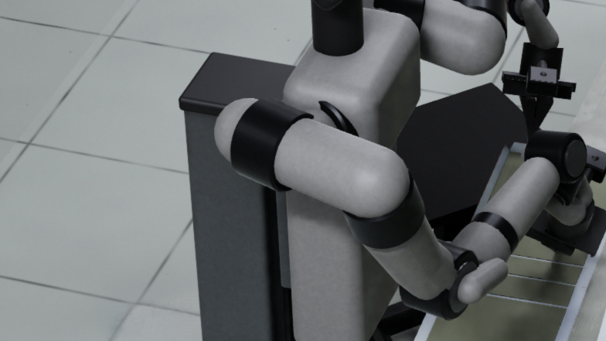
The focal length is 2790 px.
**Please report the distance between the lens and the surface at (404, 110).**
3.30 m

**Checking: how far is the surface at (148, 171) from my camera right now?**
5.32 m

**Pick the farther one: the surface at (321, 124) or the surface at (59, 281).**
the surface at (59, 281)

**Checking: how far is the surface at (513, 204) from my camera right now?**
3.42 m

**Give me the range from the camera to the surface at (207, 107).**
3.32 m

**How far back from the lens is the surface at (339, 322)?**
3.39 m

